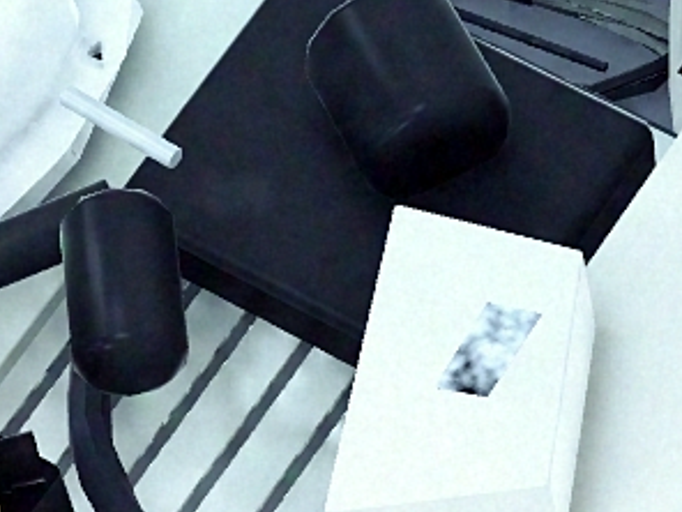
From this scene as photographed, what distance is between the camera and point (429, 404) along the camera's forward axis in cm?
187.5

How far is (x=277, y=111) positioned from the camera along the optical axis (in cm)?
202.4

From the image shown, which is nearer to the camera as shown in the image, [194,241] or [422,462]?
[422,462]

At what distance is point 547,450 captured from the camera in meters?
1.860

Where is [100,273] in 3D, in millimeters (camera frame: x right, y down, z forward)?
(-85, 6, 1946)

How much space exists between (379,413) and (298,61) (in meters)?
0.204

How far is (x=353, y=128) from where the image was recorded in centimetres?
198.3

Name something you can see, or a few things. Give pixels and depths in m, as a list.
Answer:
- white box (482, 446): 1.864 m

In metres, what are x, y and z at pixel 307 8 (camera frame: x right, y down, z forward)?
(-0.012, -0.092, 2.046)

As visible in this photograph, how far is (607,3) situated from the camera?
9.769 ft

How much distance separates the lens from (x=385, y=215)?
1.996 metres

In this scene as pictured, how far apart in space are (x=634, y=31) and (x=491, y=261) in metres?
1.080

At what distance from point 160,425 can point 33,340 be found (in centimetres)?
6.1

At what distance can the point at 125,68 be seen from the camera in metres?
2.071

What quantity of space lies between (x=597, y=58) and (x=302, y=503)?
3.353ft

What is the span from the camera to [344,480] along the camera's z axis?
1865 millimetres
